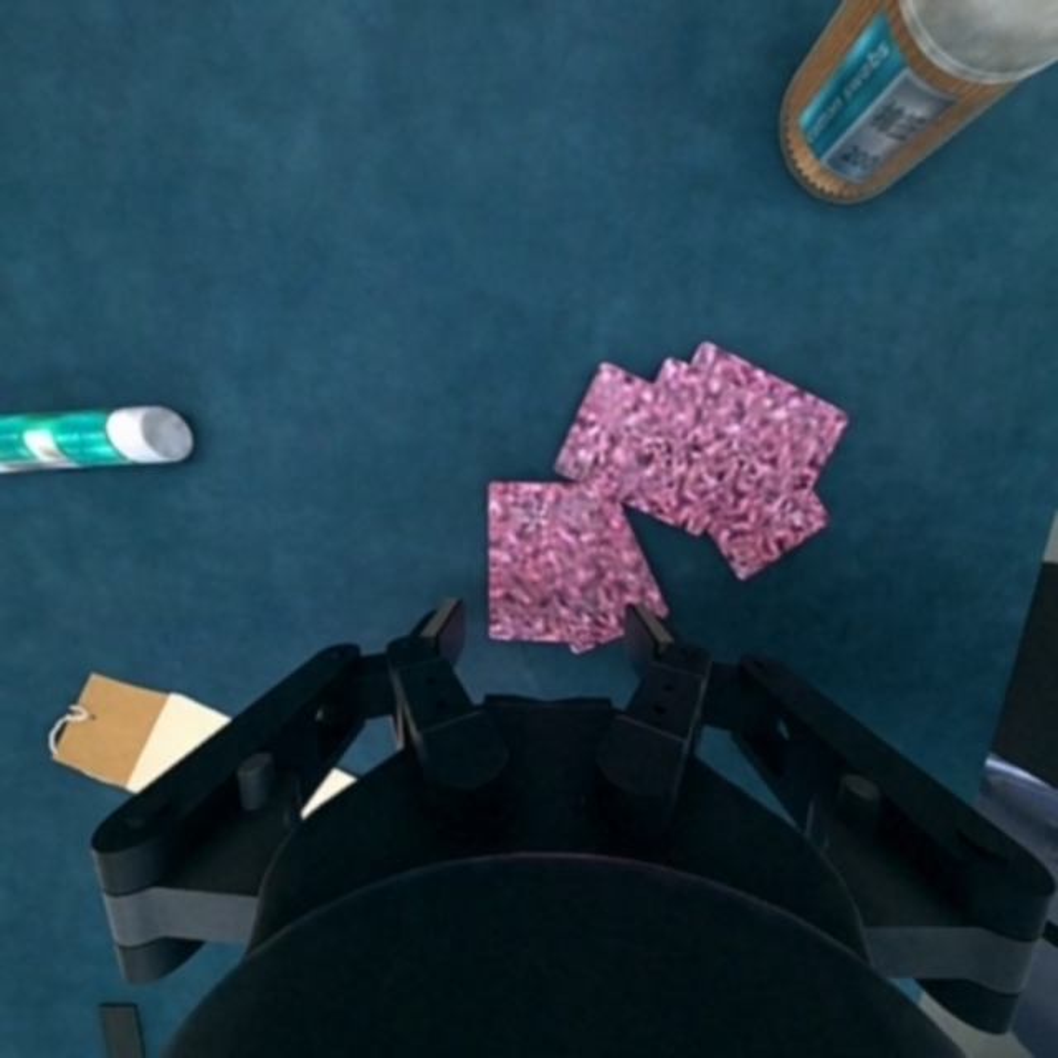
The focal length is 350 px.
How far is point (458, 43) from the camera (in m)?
0.158
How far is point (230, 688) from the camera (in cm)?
19.9
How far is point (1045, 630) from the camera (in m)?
0.232
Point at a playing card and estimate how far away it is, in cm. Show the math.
Location: (538, 566)
Edges: (543, 482), (543, 639)
Size in the image = 639 - 482 = 157 px
Real size ≈ 8.7 cm
Distance = focal length · real size / size in the image = 350 · 8.7 / 157 = 19.4 cm
